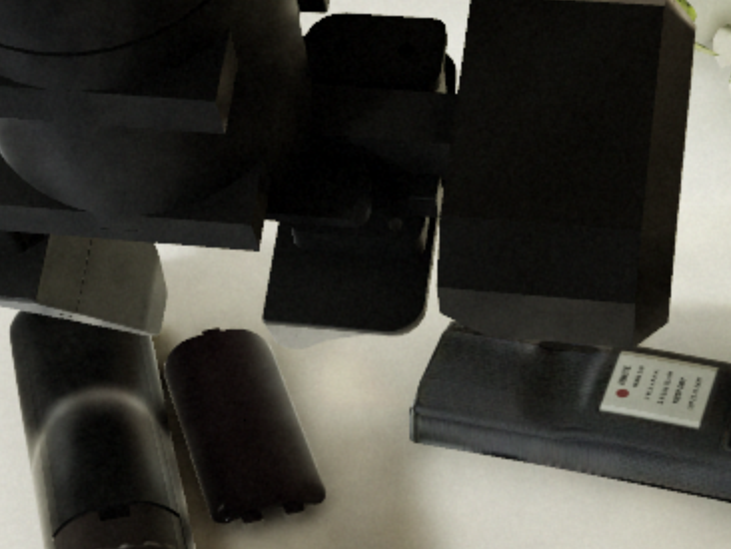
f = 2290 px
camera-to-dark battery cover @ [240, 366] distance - 26.4 inches
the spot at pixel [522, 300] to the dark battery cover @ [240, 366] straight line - 11.3 inches
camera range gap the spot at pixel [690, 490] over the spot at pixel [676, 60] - 9.3 inches
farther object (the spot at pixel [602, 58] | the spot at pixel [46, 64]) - The spot at pixel [602, 58]
